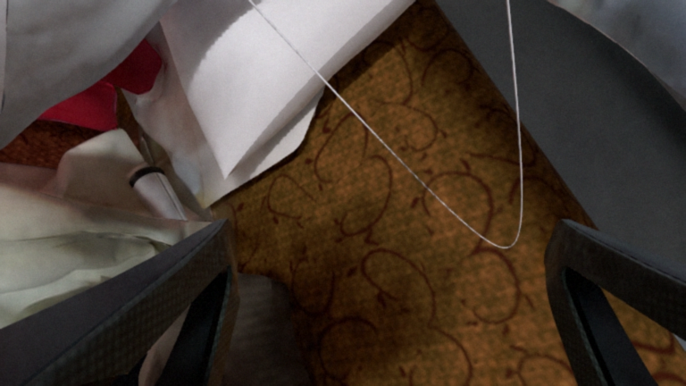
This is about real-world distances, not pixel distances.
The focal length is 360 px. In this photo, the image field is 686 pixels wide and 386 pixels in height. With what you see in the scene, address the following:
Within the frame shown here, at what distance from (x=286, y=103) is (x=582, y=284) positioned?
0.261m

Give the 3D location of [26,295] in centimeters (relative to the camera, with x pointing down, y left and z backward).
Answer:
(10.7, 33.1, -38.0)

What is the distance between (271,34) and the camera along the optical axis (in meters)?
0.271

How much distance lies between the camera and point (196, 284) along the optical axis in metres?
0.071

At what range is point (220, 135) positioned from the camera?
1.023ft

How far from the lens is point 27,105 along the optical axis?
21.5cm

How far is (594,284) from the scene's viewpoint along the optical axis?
3.44 inches

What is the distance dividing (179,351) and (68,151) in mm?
507

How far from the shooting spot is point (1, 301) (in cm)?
36.3

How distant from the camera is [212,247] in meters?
0.079

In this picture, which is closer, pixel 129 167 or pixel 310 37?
pixel 310 37

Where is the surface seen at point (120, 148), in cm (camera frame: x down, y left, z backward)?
(-6.0, 30.3, -49.6)

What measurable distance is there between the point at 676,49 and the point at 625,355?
0.101m

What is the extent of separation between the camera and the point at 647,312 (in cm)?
6.5

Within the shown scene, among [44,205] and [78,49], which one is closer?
[78,49]

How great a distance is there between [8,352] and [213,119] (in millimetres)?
285

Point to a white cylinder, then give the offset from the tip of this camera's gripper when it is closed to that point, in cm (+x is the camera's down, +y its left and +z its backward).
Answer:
[154,198], offset (-0.5, 25.0, -36.3)

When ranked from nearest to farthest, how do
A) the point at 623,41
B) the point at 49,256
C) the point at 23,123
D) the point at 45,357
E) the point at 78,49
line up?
the point at 45,357
the point at 623,41
the point at 78,49
the point at 23,123
the point at 49,256
